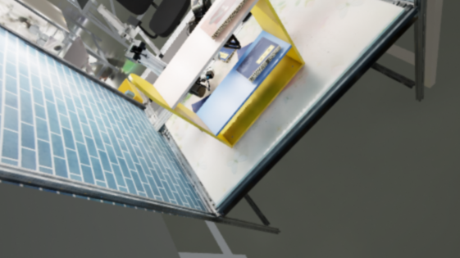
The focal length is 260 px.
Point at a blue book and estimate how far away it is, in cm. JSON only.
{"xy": [259, 60], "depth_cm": 111.0}
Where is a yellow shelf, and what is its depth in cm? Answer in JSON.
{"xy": [228, 117], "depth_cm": 114.3}
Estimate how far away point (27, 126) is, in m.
0.807
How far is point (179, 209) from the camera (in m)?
1.049
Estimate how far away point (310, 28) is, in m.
1.215
